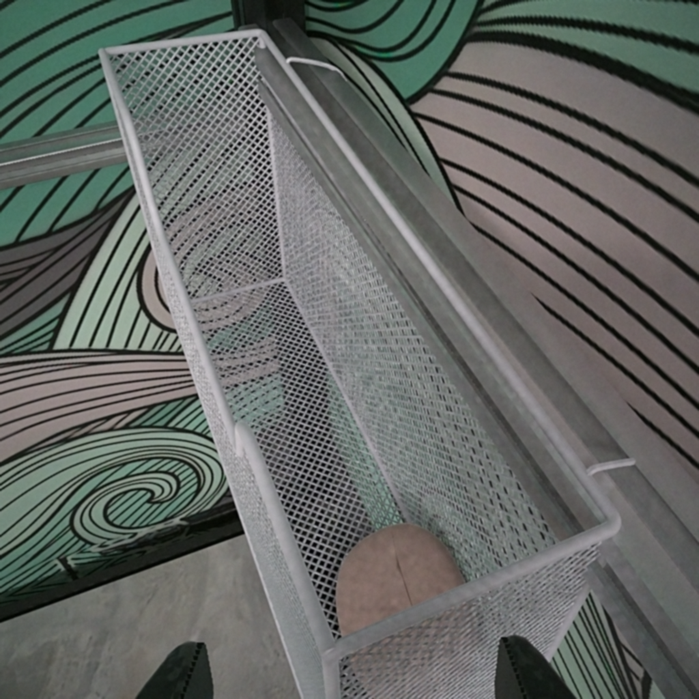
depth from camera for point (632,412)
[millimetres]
174 millimetres
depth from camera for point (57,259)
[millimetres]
419 millimetres
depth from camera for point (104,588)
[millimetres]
579 millimetres
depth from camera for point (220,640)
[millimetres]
548 millimetres
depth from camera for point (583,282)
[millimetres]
200 millimetres
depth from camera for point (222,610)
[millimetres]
564 millimetres
